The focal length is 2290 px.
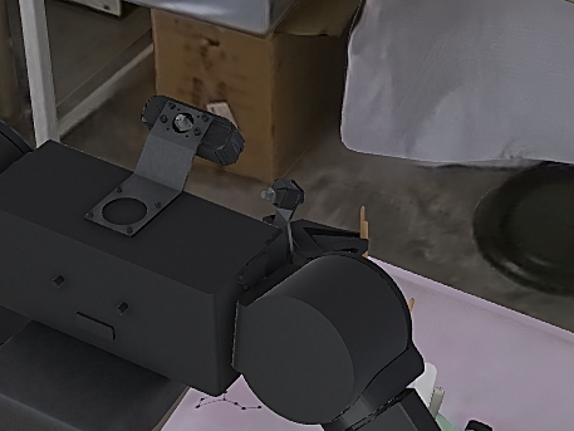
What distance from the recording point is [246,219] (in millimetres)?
2003

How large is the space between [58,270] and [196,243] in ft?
0.44

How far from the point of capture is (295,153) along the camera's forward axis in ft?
13.39

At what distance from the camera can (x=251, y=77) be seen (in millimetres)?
3927

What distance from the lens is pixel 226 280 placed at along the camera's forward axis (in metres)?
1.94

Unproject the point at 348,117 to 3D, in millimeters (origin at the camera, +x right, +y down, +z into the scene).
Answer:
(107, -170, 3977)

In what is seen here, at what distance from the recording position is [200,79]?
3988 mm

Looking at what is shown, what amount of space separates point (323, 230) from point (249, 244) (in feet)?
1.69

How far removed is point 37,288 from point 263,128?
1948mm

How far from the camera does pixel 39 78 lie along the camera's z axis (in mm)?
4025

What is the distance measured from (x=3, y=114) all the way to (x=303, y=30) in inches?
25.28

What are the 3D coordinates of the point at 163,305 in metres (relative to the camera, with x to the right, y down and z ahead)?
(-0.106, 0.078, 1.964)

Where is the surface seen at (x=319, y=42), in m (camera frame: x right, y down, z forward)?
(0.058, -0.306, 4.042)

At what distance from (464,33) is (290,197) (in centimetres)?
155.6

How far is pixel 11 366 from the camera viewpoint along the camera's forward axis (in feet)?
6.66

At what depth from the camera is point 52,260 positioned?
201.8 cm

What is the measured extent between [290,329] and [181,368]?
5.03 inches

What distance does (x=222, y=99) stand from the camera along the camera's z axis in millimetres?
3988
